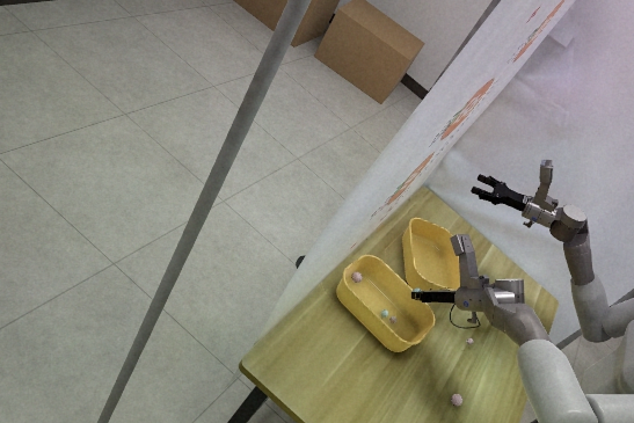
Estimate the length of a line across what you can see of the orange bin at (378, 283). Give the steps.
Actual size ≈ 25.0 cm
Edge pixels: (347, 266), (421, 340)
Size in the image = sqrt((421 - 347)^2 + (340 - 266)^2) = 105 px
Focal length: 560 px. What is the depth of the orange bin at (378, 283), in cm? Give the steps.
Depth = focal length * actual size / size in the image = 560 * 25.0 / 105 = 133.3 cm
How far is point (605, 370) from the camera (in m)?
1.319
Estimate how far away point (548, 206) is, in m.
1.482
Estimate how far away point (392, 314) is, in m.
1.428
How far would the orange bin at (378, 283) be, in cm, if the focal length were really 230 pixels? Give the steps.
Depth = focal length * actual size / size in the image = 230 * 25.0 / 105 = 54.8 cm
